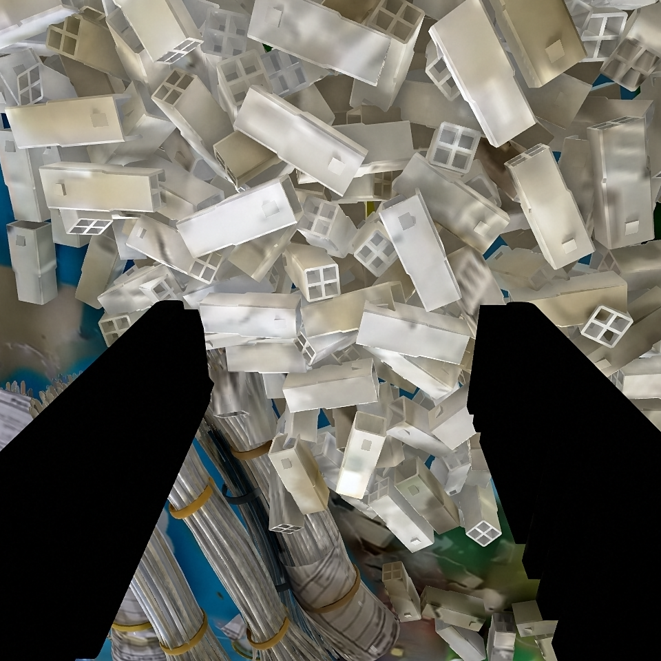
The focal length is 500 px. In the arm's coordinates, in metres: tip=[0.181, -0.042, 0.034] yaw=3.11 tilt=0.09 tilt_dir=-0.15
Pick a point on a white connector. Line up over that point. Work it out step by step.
White connector: at (431, 255)
Going straight down, the gripper lands at: (367, 240)
Error right in the image: about 0.015 m
Error up in the image: about -0.001 m
Image right, in the arm's axes = (cos(yaw), sin(yaw)) = (cos(3.11), sin(3.11)) = (-1.000, 0.032)
Image up, in the arm's axes = (-sin(yaw), cos(yaw)) = (-0.032, -1.000)
Move = error right * image right + error up * image up = 0.015 * (-1.000, 0.032) + (-0.001) * (-0.032, -1.000) = (-0.015, 0.001) m
Goal = tip + move = (0.181, -0.042) + (-0.015, 0.001) = (0.166, -0.041) m
Distance to move = sqrt((-0.015)^2 + 0.001^2) = 0.015 m
Lined up before moving (within 0.02 m)? 0.015 < 0.02, so yes
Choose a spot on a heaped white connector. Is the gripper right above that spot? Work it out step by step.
Heaped white connector: at (341, 49)
Going straight down, the gripper lands at: (367, 240)
Error right in the image: about -0.004 m
Error up in the image: about 0.040 m
Image right, in the arm's axes = (cos(yaw), sin(yaw)) = (cos(3.11), sin(3.11)) = (-1.000, 0.032)
Image up, in the arm's axes = (-sin(yaw), cos(yaw)) = (-0.032, -1.000)
Move = error right * image right + error up * image up = -0.004 * (-1.000, 0.032) + 0.040 * (-0.032, -1.000) = (0.003, -0.040) m
Goal = tip + move = (0.181, -0.042) + (0.003, -0.040) = (0.184, -0.082) m
Distance to move = sqrt(0.003^2 + (-0.040)^2) = 0.040 m
Lined up (within 0.02 m)? 0.040 >= 0.02, so no
